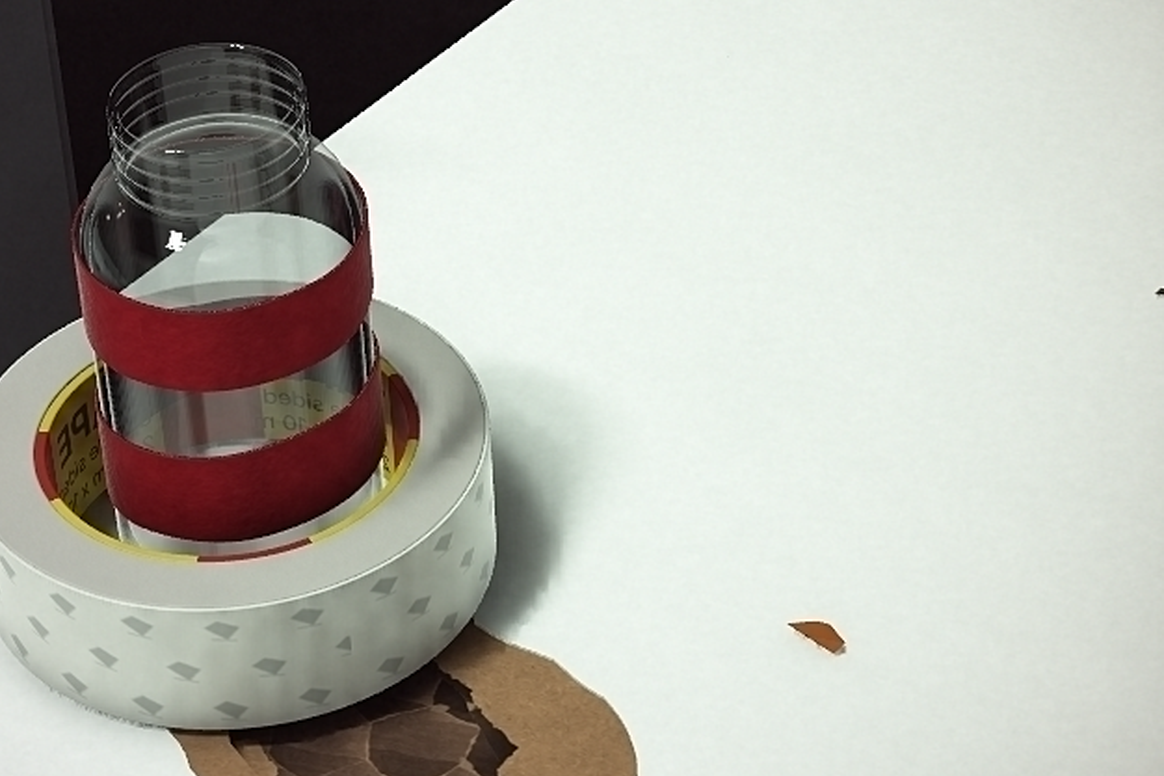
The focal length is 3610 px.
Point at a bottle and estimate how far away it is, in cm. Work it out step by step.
Location: (231, 213)
Edges: (83, 318), (373, 277)
Size in the image = √((373 − 83)² + (318 − 277)²) = 293 px
Real size ≈ 6.1 cm
Distance = focal length × real size / size in the image = 3610 × 6.1 / 293 = 75.2 cm
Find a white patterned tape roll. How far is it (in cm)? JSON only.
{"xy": [359, 635], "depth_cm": 75.5}
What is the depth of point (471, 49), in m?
0.969
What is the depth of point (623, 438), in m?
0.833
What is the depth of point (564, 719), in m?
0.760
